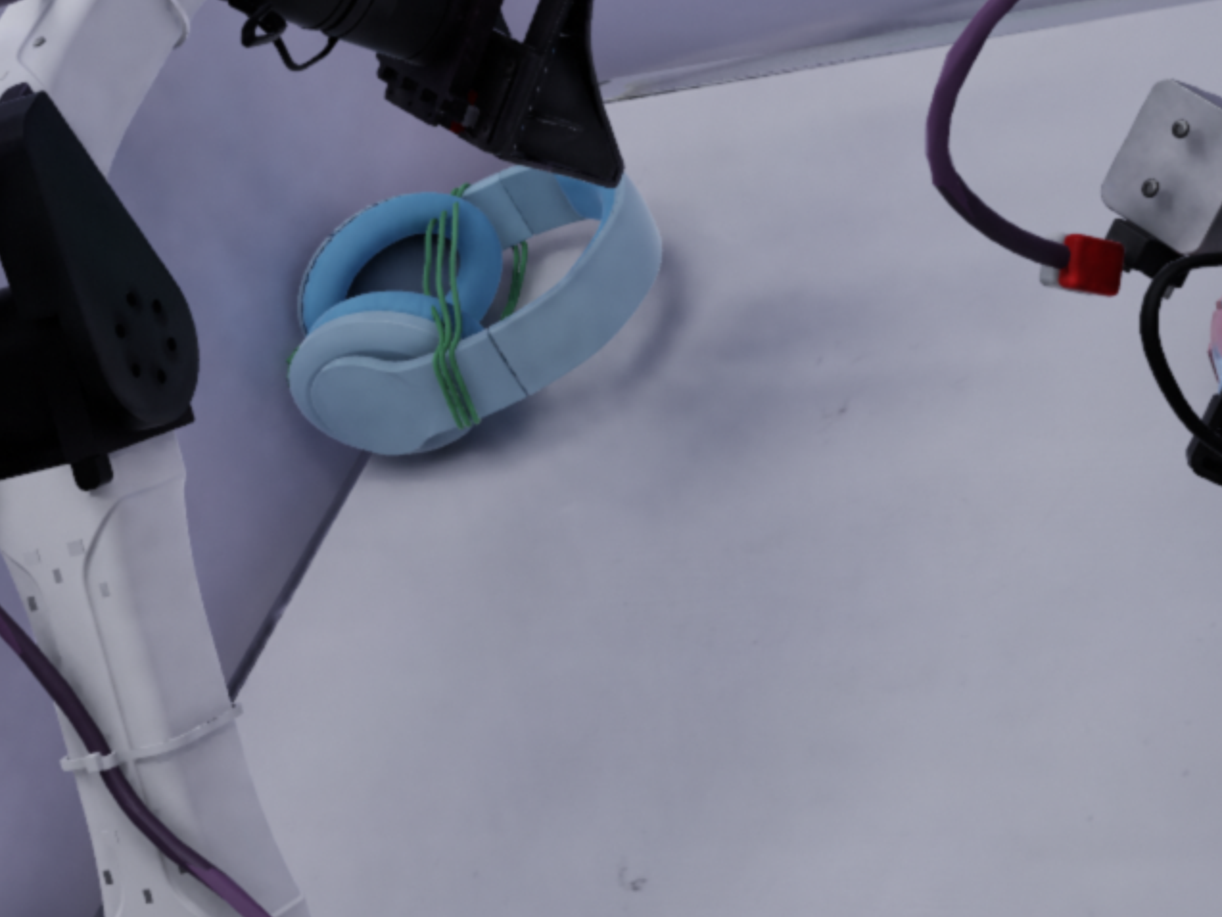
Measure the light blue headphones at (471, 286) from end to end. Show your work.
True size ≈ 20.9 cm
Edges: (291, 394), (636, 189)
Size in the image = √((636 - 291)² + (394 - 189)²) = 401 px
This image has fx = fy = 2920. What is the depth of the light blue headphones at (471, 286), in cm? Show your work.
Depth = focal length × true size / size in the image = 2920 × 20.9 / 401 = 152.2 cm
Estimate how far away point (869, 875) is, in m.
1.148
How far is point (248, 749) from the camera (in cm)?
140.7
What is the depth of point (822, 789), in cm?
119.8
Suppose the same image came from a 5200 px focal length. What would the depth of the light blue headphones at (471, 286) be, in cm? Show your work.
Depth = focal length × true size / size in the image = 5200 × 20.9 / 401 = 271.0 cm
